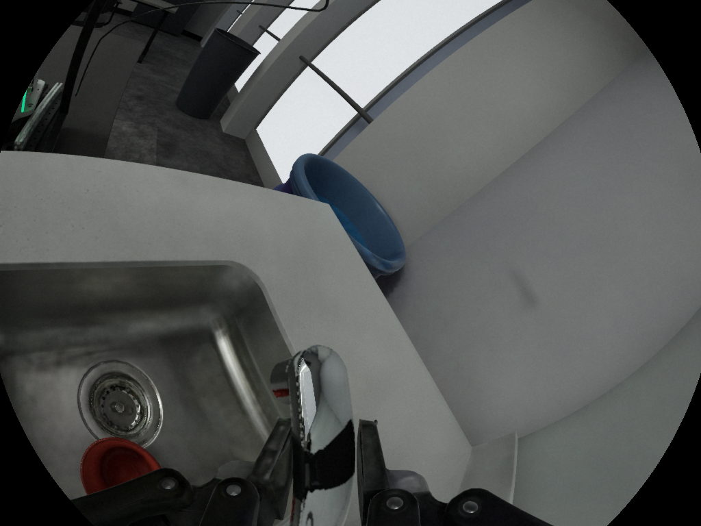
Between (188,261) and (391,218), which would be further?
(391,218)

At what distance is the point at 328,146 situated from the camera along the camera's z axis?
165.3 centimetres

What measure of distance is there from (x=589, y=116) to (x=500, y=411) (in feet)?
3.55

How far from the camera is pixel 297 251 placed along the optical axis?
37.4cm

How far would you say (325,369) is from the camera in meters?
0.09

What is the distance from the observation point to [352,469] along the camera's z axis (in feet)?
0.24

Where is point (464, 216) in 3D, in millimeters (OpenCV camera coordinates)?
(434, -176, 888)

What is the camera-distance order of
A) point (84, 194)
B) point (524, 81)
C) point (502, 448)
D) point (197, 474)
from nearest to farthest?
point (84, 194)
point (197, 474)
point (502, 448)
point (524, 81)

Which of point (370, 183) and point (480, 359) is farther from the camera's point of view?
point (370, 183)

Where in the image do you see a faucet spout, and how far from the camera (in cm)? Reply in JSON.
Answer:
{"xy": [321, 431], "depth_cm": 7.2}

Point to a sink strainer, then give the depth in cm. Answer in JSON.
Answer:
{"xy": [122, 419], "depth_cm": 18.4}

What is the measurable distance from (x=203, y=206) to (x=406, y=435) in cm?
41.2

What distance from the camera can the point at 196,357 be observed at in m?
0.30

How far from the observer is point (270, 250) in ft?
1.08

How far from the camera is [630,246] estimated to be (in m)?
0.31

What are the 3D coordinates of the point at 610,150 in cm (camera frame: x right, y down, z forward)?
(81.8, -35.4, 43.3)

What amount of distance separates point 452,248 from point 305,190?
1.749 ft

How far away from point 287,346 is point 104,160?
322 millimetres

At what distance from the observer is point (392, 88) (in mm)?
1392
